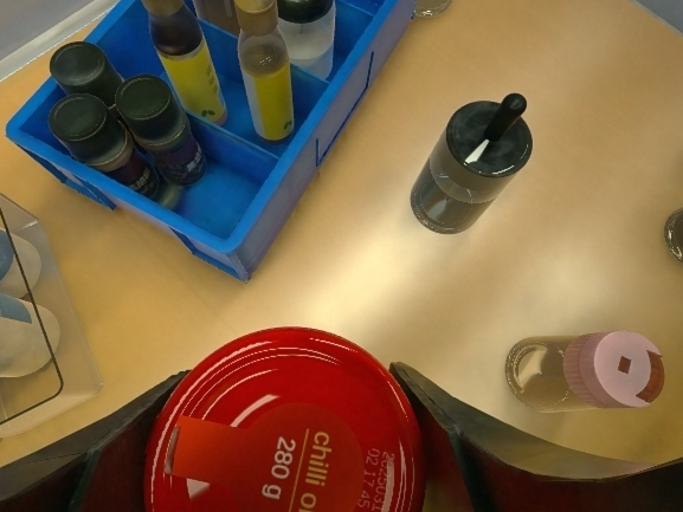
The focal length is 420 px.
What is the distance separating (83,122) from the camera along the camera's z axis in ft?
0.937

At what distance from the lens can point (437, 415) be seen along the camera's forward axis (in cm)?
9.3

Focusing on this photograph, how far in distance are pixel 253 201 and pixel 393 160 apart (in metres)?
0.171

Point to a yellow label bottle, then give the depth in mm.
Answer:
[185, 38], 301 mm

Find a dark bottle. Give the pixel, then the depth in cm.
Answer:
[182,168], 35.5 cm

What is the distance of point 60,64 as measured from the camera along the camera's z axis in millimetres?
299

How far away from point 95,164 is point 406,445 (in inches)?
12.11

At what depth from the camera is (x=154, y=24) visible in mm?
292

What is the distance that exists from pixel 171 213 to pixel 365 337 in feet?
0.607

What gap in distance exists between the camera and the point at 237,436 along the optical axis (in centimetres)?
9.6

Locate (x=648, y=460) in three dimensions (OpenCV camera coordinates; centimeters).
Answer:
(25.3, 16.9, 34.3)

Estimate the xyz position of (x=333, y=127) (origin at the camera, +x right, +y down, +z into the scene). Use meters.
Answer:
(-0.008, -0.114, 0.371)

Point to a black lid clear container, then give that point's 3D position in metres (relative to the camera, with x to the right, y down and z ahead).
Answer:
[501, 142], at (0.111, -0.079, 0.294)

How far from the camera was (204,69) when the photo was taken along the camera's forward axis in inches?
13.09

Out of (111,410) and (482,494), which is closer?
(482,494)

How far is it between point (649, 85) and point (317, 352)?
53.7 cm

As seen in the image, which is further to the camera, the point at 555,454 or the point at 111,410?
the point at 111,410

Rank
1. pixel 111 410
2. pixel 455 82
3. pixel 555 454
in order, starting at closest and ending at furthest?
1. pixel 555 454
2. pixel 111 410
3. pixel 455 82

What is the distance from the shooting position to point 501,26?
0.474 m

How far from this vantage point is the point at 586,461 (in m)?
0.062
